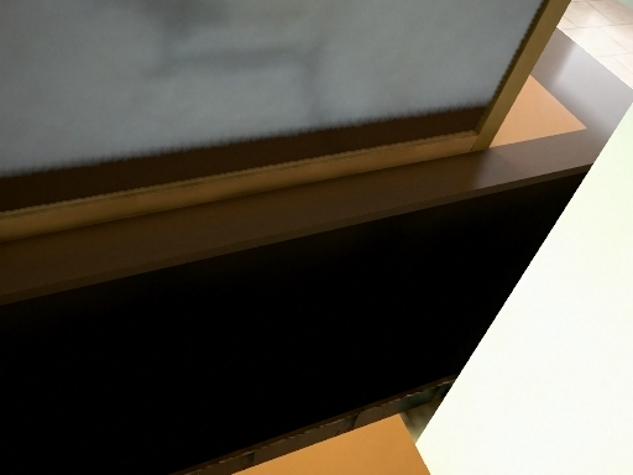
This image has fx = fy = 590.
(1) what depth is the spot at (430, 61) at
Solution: The image puts the spot at (430, 61) at a depth of 0.830 m.
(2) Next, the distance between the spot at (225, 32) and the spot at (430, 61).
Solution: The distance from the spot at (225, 32) to the spot at (430, 61) is 0.313 m.
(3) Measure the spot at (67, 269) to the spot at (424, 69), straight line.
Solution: Measured point to point, the spot at (67, 269) and the spot at (424, 69) are 0.563 m apart.
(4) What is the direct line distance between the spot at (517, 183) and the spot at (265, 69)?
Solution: The distance from the spot at (517, 183) to the spot at (265, 69) is 0.521 m.
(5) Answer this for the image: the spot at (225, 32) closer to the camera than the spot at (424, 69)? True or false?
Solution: true
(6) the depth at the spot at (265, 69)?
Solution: The spot at (265, 69) sits 0.729 m from the camera.
